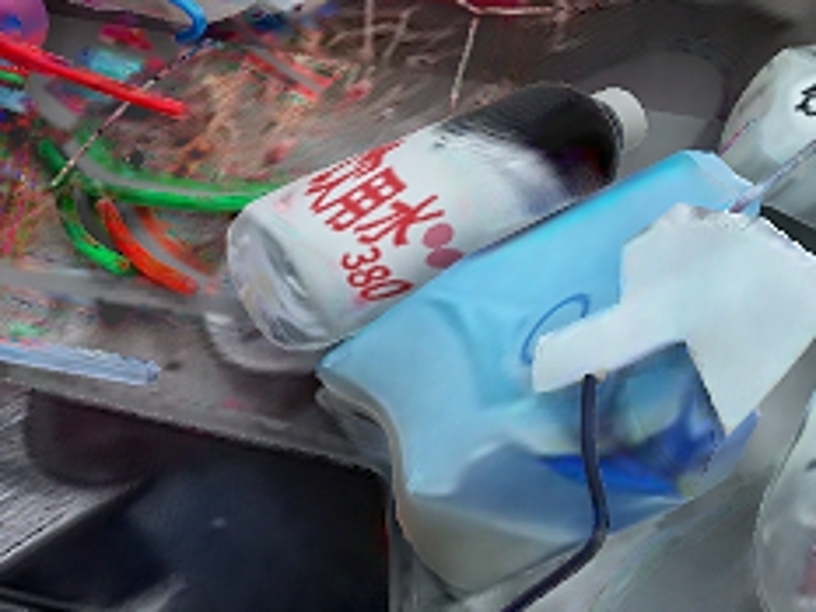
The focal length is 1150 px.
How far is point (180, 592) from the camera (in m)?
0.35
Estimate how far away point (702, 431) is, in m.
0.35
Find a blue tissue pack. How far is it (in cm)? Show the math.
Location: (695, 319)
Opposite edges: (392, 483), (804, 248)
Apparent span = √((804 - 392)² + (483 - 248)²) = 474 px
Physical span ≈ 13.9 cm
Depth = focal length × physical span / apparent span = 1150 × 13.9 / 474 = 33.7 cm
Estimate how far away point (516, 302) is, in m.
0.37
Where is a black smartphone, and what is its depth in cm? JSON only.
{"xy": [152, 484], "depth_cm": 36.1}
